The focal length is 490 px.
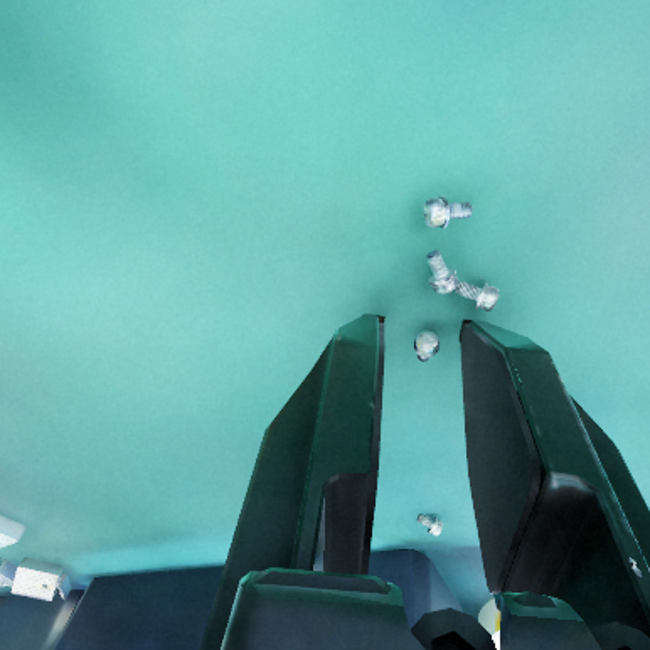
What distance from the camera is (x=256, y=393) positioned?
5.21 inches

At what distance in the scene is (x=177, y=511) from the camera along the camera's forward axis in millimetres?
184

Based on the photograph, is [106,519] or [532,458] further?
[106,519]

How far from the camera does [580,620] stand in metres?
0.026

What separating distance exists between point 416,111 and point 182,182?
0.045 meters

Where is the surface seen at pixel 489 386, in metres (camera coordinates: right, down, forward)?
(0.027, 0.010, 0.078)

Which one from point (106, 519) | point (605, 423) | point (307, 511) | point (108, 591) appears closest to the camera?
point (307, 511)

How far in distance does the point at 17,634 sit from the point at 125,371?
19.2 cm

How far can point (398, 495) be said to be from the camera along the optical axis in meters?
0.158

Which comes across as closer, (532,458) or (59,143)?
(532,458)

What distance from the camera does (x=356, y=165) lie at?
3.36 inches

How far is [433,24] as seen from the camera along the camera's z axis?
6.9cm

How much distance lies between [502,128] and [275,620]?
0.076 m

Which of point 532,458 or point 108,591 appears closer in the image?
point 532,458

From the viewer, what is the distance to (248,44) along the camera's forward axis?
0.246 ft

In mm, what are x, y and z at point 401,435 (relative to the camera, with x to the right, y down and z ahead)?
(22, 31, 136)

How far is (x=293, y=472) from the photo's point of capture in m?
0.064

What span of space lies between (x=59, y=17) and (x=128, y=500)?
154 millimetres

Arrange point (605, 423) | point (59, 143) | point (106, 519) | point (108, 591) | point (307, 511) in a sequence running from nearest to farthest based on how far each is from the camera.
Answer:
point (307, 511)
point (59, 143)
point (605, 423)
point (106, 519)
point (108, 591)

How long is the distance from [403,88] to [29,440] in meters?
0.154

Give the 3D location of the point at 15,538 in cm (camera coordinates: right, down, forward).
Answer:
(-11.7, 8.2, 20.4)

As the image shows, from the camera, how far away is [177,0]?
0.239 ft

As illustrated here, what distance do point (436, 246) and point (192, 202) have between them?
1.88 inches
